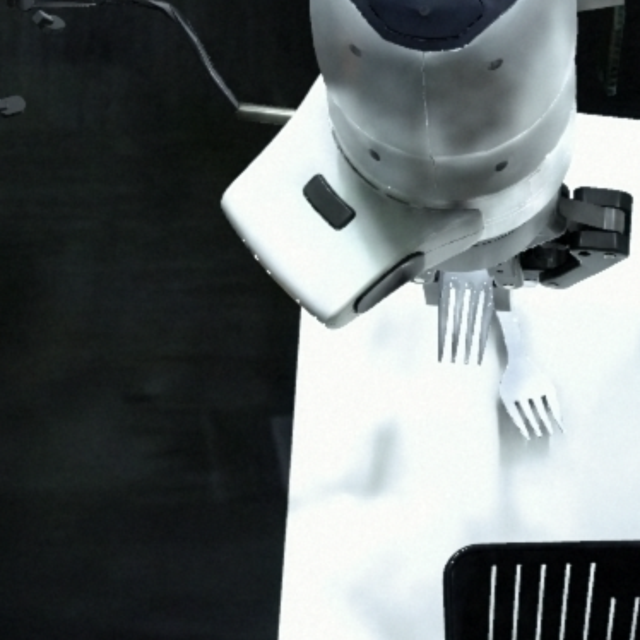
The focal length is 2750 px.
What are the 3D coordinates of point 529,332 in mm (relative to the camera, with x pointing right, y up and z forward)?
(99, -6, 1302)

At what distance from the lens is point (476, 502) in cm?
124.9

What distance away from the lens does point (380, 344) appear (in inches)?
51.19

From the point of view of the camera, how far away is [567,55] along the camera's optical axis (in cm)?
89.9

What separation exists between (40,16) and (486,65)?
15.2 cm

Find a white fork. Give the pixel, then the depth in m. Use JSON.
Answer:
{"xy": [461, 283], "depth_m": 1.172}

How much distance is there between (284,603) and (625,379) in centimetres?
19.6

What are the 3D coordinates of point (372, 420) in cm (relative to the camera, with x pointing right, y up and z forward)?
(2.4, -4.6, 127.6)

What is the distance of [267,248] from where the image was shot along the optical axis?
0.979m

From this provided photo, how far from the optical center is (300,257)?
974 mm

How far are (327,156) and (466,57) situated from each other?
13.5cm

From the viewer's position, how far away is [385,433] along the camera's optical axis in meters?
1.272

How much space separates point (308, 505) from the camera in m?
1.250

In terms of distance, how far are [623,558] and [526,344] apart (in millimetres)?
206

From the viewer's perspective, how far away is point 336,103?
0.920 metres

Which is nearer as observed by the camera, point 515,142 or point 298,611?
point 515,142
